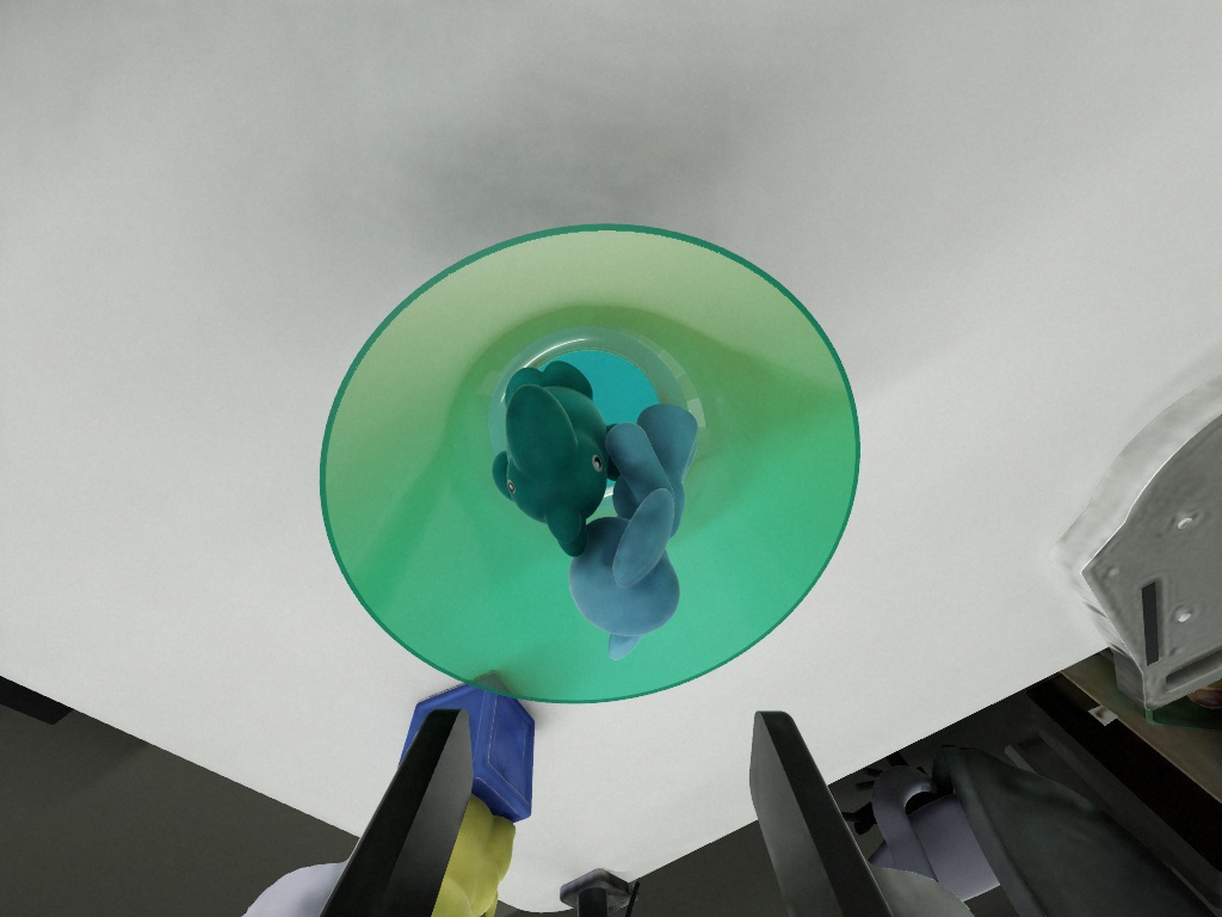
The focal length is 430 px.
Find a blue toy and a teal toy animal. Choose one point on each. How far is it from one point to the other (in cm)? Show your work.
Blue toy: pixel (624, 602), depth: about 13.0 cm
Teal toy animal: pixel (563, 468), depth: about 13.0 cm
Difference across the image: about 4.4 cm
Depth difference = 13.0 - 13.0 = 0.0 cm
Total distance = sqrt(difference across the image^2 + depth difference^2) = sqrt(4.4^2 + 0.0^2) = 4.4 cm
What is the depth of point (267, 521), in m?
0.199
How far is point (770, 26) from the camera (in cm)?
14.7
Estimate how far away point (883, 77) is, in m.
0.157
